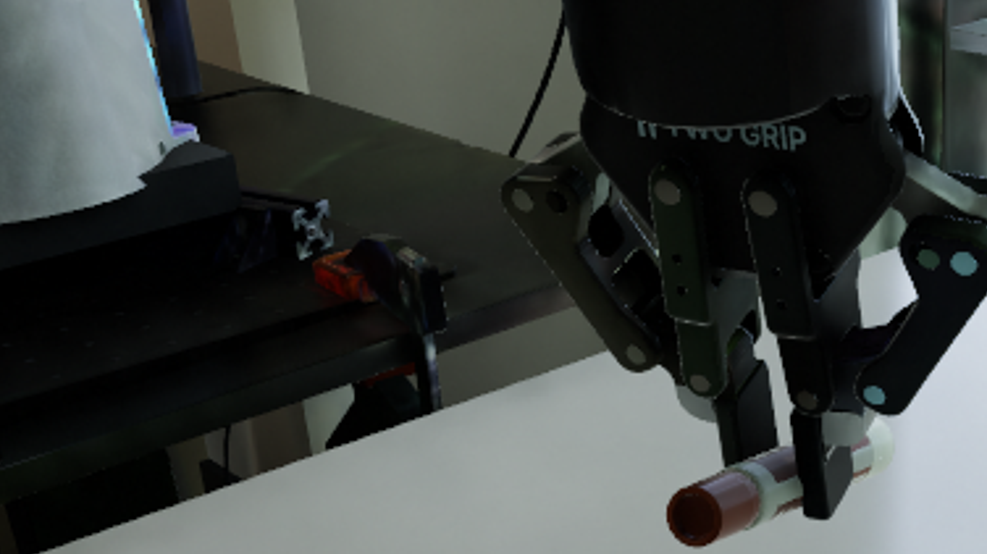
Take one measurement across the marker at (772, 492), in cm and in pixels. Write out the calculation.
Actual size: about 1.6 cm
Edges: (756, 456), (782, 514)
Apparent size = sqrt((782 - 756)^2 + (514 - 456)^2) = 64 px
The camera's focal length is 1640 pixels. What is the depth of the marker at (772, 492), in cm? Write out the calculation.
Distance from the camera = focal length * actual size / apparent size = 1640 * 1.6 / 64 = 41.0 cm
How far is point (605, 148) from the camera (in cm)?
39.2
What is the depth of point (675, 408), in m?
0.694
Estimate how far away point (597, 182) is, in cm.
40.8
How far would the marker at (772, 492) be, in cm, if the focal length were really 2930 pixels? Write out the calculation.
Distance from the camera = focal length * actual size / apparent size = 2930 * 1.6 / 64 = 73.2 cm
